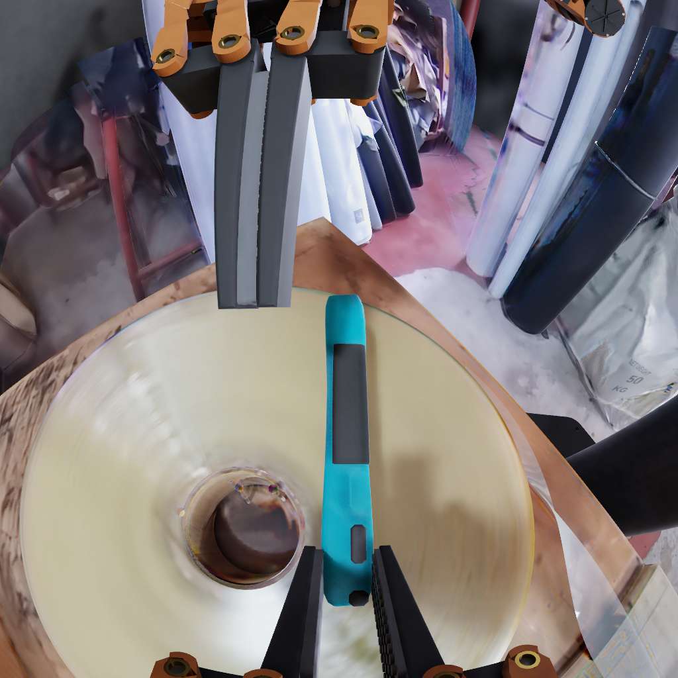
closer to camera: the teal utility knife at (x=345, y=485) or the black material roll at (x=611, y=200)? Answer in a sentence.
The teal utility knife is nearer.
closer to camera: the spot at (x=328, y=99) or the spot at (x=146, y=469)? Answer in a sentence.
The spot at (x=146, y=469) is nearer.
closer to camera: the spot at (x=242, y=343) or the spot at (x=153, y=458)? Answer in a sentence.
The spot at (x=153, y=458) is nearer.
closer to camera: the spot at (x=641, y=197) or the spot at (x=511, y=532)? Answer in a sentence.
The spot at (x=511, y=532) is nearer.
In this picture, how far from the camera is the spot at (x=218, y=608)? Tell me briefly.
Somewhere near 14.6 centimetres.
